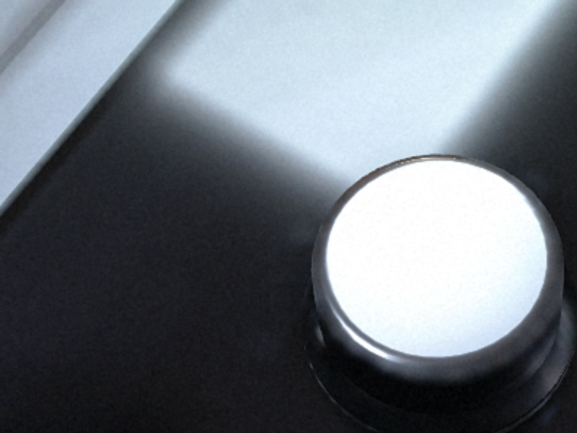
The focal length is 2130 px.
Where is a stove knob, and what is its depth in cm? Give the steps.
Pixel: (419, 255)
Edges: (437, 153), (437, 413)
Apparent span = 413 - 153 = 260 px
Real span ≈ 4.3 cm
Depth = focal length × real span / apparent span = 2130 × 4.3 / 260 = 35.2 cm
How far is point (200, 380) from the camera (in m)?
0.361
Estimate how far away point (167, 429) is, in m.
0.357
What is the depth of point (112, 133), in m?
0.383
